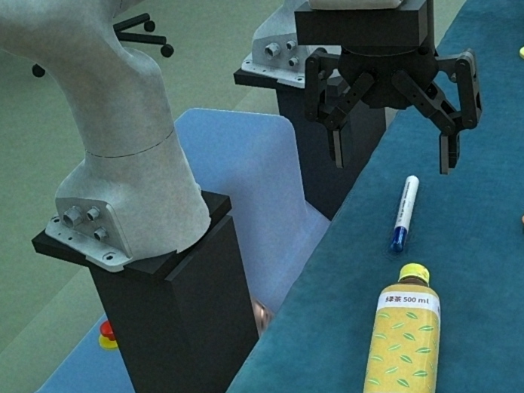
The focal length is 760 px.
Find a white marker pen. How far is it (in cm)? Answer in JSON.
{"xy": [412, 183], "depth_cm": 97.9}
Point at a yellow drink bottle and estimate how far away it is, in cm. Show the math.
Position in the image: (414, 336)
Opposite edges: (368, 353), (437, 359)
Apparent size = sqrt((437 - 368)**2 + (359 - 353)**2) = 69 px
Actual size ~ 6.4 cm
Distance = focal length * actual size / apparent size = 760 * 6.4 / 69 = 70.5 cm
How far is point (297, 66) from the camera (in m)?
1.28
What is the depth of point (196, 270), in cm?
95.9
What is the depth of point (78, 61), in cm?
77.1
